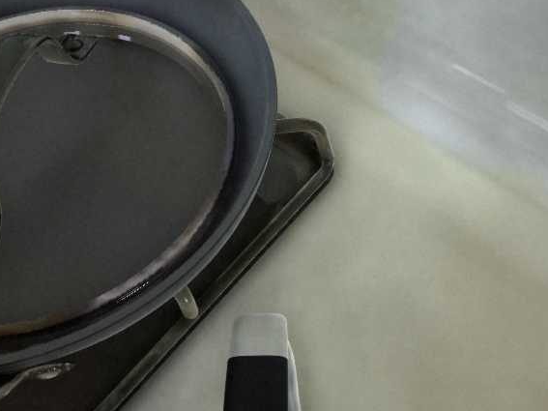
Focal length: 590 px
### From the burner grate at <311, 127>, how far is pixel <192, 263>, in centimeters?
11.0cm

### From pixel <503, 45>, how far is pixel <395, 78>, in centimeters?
6.2cm

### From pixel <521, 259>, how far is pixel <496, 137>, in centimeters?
6.6cm

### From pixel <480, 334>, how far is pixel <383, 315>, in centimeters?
4.4cm

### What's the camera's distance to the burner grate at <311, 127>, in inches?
10.9in

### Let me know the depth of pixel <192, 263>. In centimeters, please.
19.3cm

